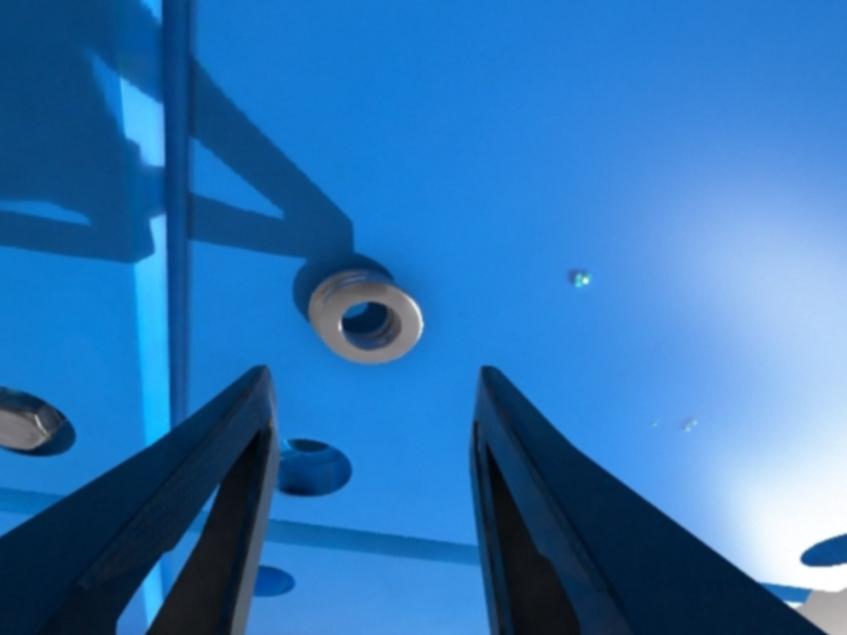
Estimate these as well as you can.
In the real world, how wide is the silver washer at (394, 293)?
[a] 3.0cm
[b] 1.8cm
a
